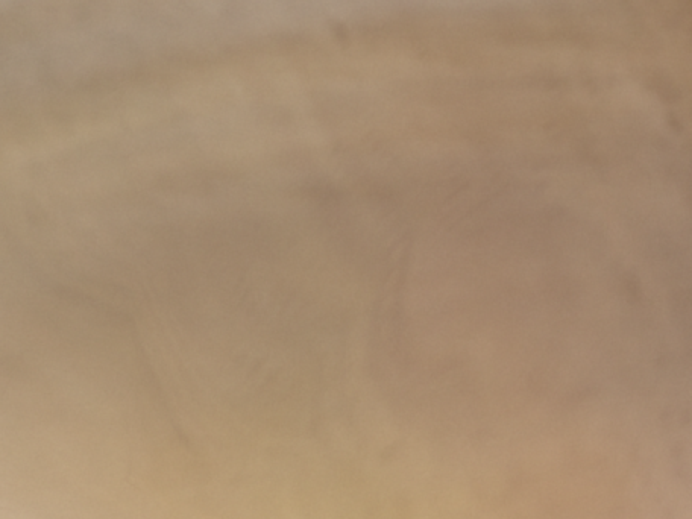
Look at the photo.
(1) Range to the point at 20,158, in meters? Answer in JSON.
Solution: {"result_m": 0.068}
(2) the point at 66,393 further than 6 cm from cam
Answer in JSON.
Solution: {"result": true}
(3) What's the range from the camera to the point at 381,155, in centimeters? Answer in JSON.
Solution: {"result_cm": 6.9}
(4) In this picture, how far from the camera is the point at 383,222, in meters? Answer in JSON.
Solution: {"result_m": 0.071}
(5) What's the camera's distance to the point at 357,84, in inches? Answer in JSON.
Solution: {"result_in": 2.7}
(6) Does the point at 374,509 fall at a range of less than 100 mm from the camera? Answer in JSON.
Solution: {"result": true}
